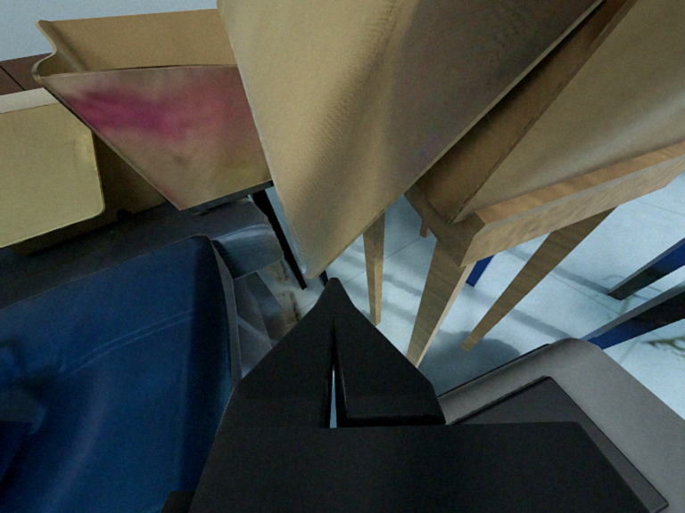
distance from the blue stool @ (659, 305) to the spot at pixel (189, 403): 72 cm.
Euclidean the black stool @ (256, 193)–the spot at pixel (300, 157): 38 cm.
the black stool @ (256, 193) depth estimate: 47 cm.
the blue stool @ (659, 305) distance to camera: 38 cm.
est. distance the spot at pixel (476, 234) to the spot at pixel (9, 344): 46 cm.
